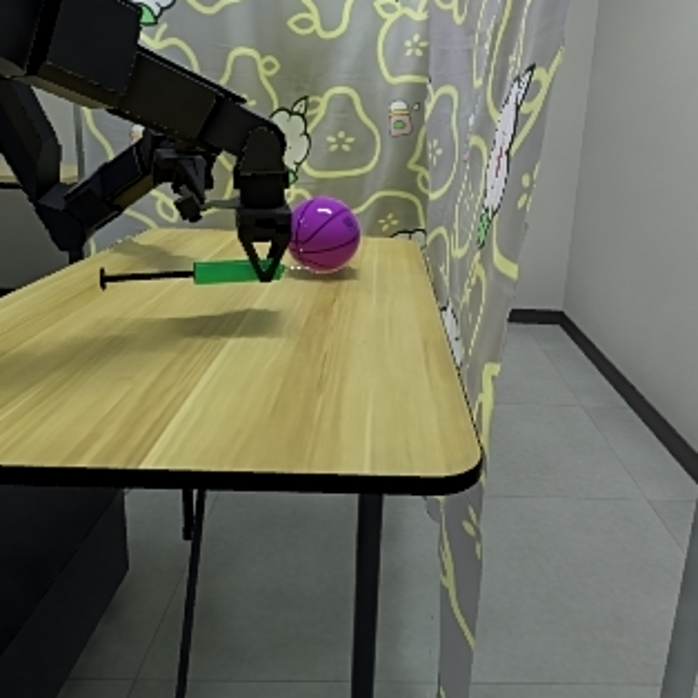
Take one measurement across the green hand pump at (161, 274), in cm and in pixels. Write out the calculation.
Physical size ~ 18.4 cm
Edge pixels: (100, 278), (253, 270)
Size in the image = sqrt((253 - 100)**2 + (278 - 270)**2) = 153 px
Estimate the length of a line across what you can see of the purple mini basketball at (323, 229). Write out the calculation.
Physical size ~ 12.6 cm
Edge pixels: (323, 197), (323, 272)
Size in the image = 272 - 197 = 75 px
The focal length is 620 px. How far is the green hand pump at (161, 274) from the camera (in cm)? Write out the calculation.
Distance from the camera = focal length * physical size / size in the image = 620 * 18.4 / 153 = 74.6 cm
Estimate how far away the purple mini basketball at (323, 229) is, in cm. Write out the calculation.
Distance from the camera = focal length * physical size / size in the image = 620 * 12.6 / 75 = 104.2 cm
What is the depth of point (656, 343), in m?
2.187
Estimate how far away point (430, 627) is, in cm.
127.9
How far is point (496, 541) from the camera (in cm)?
155.8
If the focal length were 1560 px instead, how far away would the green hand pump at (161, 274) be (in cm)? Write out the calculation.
Distance from the camera = focal length * physical size / size in the image = 1560 * 18.4 / 153 = 187.6 cm
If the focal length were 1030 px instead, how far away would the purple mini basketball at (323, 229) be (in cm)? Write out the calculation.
Distance from the camera = focal length * physical size / size in the image = 1030 * 12.6 / 75 = 173.0 cm
